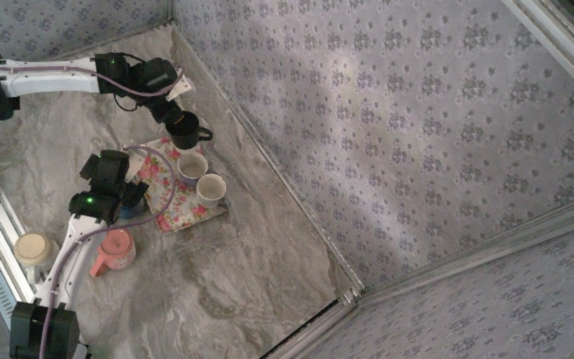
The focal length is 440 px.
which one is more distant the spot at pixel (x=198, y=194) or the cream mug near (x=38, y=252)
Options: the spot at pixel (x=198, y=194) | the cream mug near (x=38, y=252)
the spot at pixel (x=198, y=194)
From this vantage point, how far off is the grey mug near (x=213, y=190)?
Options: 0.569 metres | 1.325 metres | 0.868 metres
1.325 metres
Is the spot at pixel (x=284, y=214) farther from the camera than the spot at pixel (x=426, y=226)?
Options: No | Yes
Yes
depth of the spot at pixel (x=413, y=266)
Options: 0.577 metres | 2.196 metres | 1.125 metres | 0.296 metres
1.125 metres
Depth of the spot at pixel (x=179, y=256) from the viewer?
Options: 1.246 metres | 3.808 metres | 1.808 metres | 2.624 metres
1.246 metres
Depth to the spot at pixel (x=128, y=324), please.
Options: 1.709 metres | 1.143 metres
1.143 metres
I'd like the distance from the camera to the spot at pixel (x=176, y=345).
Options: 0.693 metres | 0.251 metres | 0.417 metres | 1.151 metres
1.151 metres
